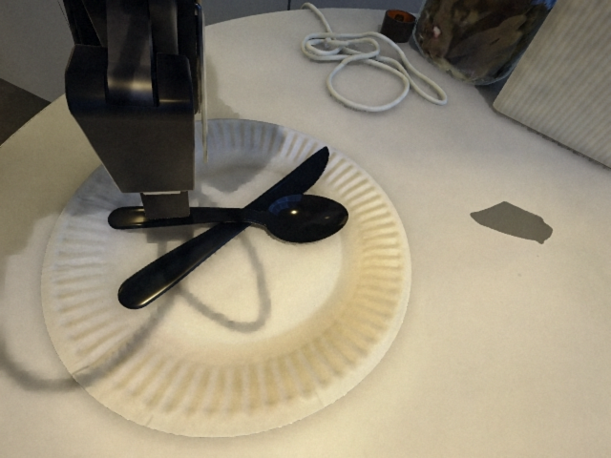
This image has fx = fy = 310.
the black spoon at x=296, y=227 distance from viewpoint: 0.224 m.
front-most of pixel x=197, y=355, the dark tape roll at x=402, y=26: Pixel x=197, y=355.
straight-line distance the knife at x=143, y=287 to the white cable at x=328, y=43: 0.361 m.
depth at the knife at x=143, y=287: 0.179 m.
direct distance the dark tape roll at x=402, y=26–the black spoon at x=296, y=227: 0.366 m.
